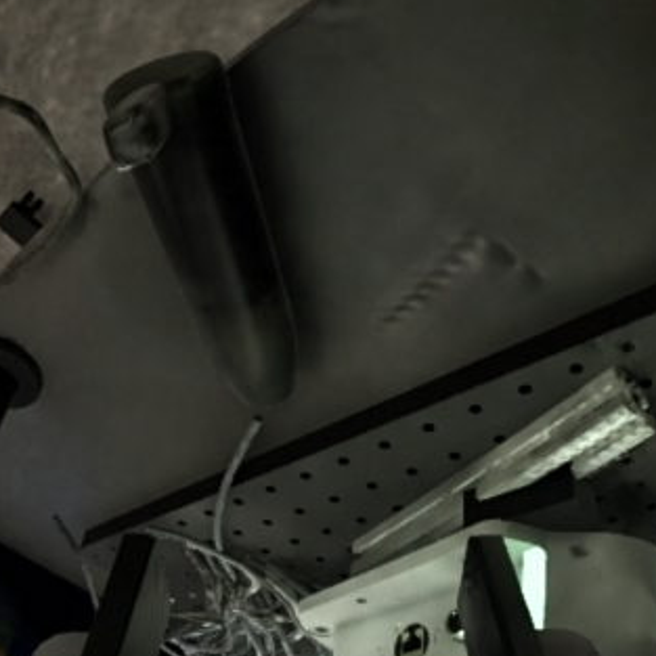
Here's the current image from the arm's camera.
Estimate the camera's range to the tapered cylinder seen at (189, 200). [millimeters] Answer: Roughly 207 mm.
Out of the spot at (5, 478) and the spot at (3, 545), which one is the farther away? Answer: The spot at (3, 545).
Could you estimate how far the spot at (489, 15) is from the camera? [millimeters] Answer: Roughly 194 mm.
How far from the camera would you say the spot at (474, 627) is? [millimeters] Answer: Roughly 118 mm.
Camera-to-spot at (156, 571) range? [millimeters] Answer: Roughly 124 mm.
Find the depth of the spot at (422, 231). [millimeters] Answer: Roughly 253 mm.
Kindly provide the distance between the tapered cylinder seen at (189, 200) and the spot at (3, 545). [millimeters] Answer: Roughly 408 mm.
